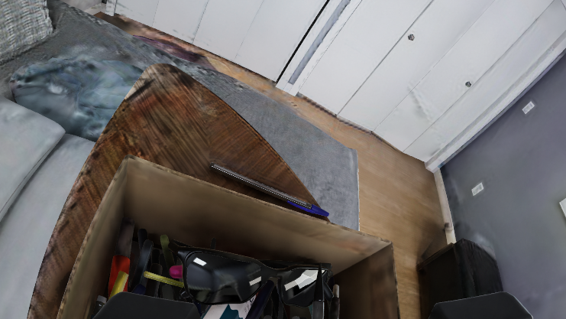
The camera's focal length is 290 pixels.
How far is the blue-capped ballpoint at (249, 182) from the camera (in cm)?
32.5
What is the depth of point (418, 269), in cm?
179.0
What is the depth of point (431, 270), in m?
1.68
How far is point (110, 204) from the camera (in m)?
0.13
